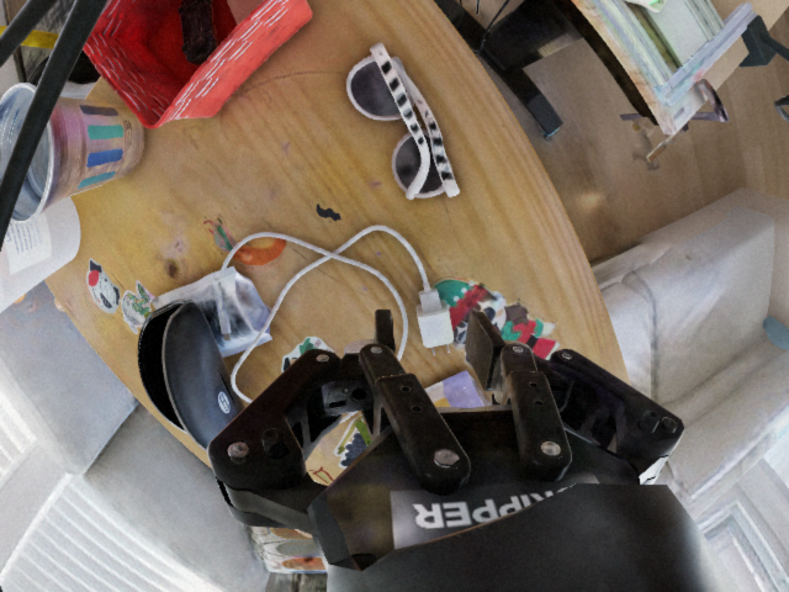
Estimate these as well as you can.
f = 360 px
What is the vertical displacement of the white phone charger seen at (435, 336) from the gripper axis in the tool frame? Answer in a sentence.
Offset is 5.7 cm down.
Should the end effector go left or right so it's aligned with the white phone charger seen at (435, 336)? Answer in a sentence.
That's right.
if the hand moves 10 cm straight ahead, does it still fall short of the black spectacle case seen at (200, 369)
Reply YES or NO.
NO
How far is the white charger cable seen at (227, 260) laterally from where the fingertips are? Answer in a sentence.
I'd say 14.5 cm left.
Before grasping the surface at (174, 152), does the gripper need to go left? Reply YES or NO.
YES
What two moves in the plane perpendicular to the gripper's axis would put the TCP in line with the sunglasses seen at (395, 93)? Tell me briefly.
0.9 cm left and 12.7 cm up.
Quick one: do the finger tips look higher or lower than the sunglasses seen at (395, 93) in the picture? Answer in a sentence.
The finger tips are lower in the picture.
